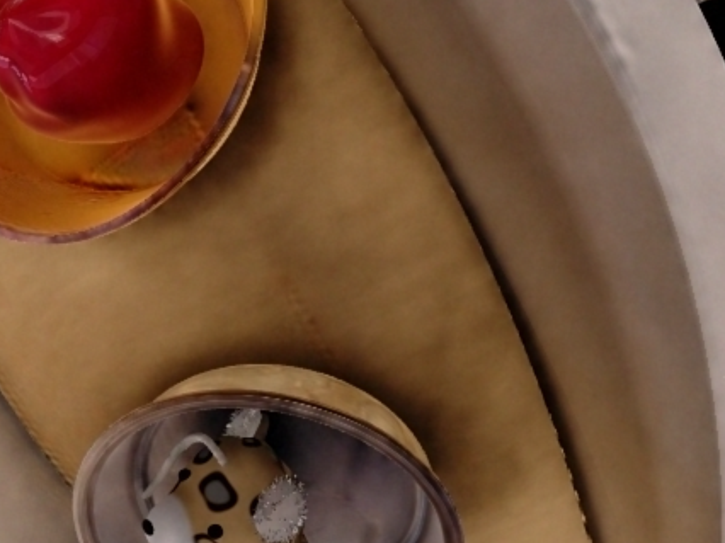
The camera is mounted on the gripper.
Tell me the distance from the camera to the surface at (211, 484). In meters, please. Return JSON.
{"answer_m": 0.095}
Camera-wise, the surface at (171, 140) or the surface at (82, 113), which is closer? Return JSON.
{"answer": "surface at (82, 113)"}
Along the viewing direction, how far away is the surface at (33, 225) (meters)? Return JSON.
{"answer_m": 0.080}
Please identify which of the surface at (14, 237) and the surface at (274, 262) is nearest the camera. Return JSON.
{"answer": "surface at (14, 237)"}
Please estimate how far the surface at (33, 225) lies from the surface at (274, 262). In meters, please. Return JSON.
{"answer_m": 0.055}
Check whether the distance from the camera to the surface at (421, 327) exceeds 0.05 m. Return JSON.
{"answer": true}
